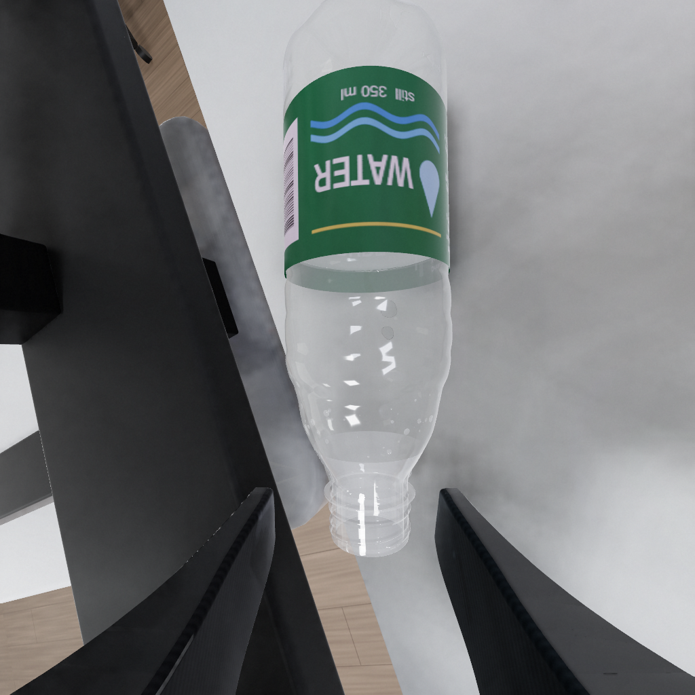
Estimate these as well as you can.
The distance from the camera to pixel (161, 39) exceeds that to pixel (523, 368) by 46.8 inches.
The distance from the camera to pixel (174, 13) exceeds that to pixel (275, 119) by 1.3 inches.
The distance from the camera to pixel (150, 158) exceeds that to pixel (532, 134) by 1.5 inches.
